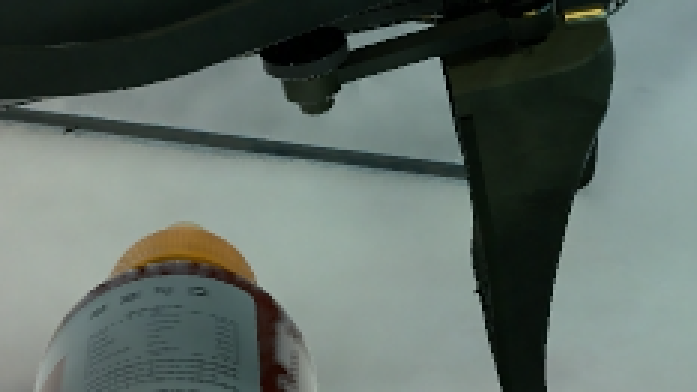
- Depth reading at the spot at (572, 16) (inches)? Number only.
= 14.9
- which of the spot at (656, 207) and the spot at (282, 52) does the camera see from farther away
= spot at (656, 207)
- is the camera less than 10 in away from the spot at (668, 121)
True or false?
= False
